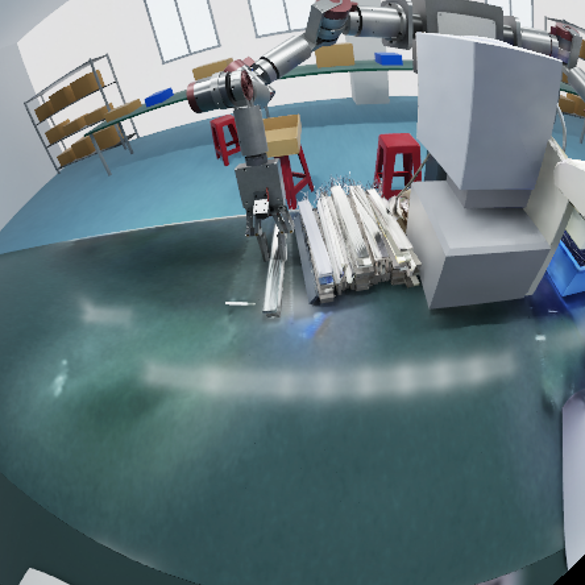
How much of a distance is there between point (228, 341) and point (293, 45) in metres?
0.738

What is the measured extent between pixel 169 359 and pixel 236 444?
0.716 ft

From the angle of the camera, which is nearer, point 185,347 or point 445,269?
point 445,269

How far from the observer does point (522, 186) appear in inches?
15.16

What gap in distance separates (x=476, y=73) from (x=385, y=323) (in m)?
0.432

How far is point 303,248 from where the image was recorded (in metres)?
0.639

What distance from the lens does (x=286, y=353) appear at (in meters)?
0.504

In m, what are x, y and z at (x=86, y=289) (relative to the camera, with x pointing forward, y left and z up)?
(0.697, 0.589, -0.005)

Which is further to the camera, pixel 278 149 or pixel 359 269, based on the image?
pixel 278 149

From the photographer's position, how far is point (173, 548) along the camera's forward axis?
0.979 ft

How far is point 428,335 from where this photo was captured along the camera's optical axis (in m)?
0.479

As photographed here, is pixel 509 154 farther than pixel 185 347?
No

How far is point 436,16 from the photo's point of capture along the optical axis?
48.4cm

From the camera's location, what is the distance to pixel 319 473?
0.368 meters

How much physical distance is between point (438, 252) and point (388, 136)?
1.572 m

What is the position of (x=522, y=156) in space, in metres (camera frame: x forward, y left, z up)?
(0.342, -0.386, 0.209)

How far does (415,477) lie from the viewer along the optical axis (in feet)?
1.108
